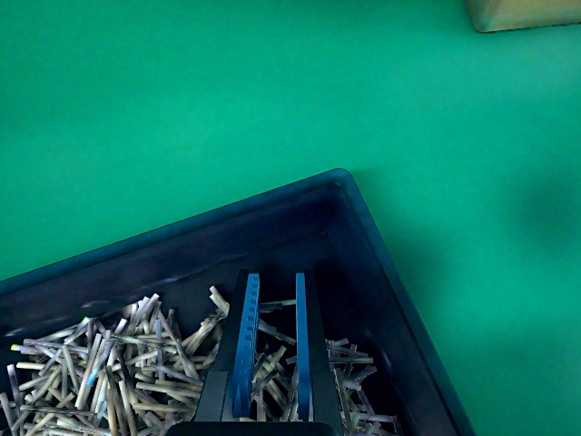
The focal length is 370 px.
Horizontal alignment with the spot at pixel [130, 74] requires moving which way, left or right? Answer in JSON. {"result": "left"}
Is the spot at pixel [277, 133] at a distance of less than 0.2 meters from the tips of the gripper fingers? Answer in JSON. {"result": true}
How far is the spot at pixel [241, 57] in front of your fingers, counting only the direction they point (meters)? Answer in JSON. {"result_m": 0.105}
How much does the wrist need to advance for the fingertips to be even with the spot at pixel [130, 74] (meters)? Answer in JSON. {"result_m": 0.097}
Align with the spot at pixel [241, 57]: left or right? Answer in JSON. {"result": "left"}
